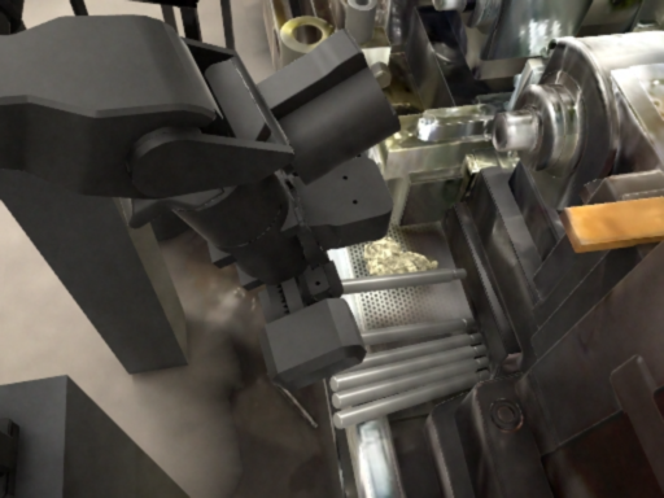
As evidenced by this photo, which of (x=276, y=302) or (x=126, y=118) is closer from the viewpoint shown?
(x=126, y=118)

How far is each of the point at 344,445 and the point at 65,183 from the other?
493mm

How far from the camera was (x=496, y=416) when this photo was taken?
434 millimetres

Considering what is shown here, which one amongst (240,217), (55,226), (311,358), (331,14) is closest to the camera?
(240,217)

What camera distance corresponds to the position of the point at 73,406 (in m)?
0.543

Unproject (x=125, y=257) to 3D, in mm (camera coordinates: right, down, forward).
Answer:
(-343, 14, 970)

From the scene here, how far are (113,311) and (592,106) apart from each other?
95.7 centimetres

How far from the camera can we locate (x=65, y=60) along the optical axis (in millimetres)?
228

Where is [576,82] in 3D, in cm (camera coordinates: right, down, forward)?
(17.7, -12.1, 42.4)

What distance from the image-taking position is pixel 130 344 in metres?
1.259

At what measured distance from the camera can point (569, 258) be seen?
0.407 m

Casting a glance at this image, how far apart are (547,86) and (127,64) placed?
319 millimetres

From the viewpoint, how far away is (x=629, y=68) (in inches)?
15.82

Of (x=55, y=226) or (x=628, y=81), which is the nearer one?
(x=628, y=81)

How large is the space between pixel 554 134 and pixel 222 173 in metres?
0.270

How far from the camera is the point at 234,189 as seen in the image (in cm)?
29.6

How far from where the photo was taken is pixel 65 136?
223mm
